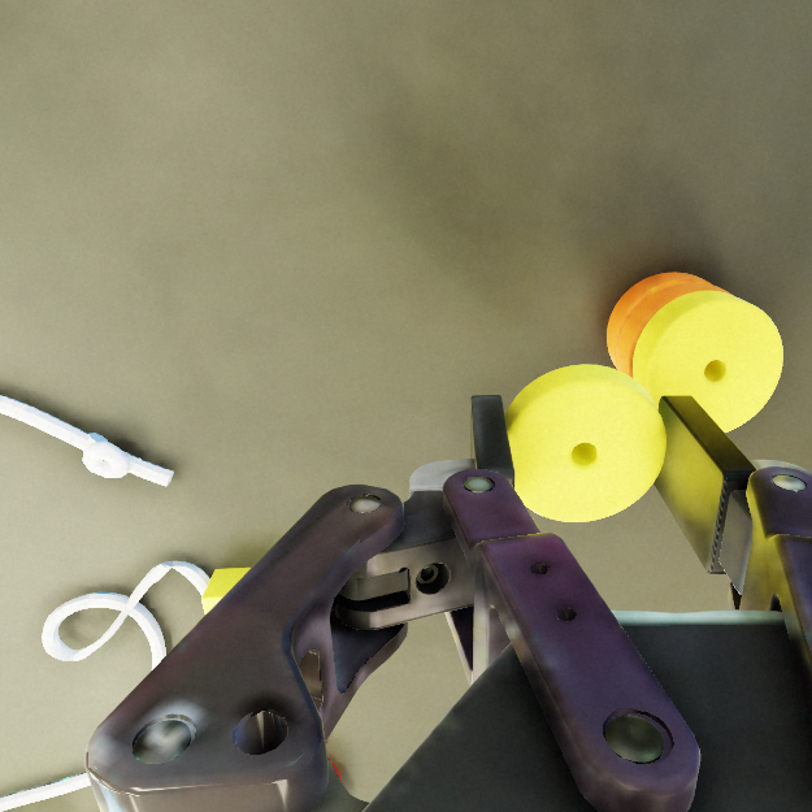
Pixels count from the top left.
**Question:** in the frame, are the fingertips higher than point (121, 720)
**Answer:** yes

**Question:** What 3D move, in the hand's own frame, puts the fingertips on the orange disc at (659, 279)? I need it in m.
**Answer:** right: 0.027 m, up: 0.024 m and forward: 0.042 m

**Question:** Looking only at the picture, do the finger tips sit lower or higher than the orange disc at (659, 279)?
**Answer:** lower

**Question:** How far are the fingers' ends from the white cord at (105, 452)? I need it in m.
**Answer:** 0.133 m

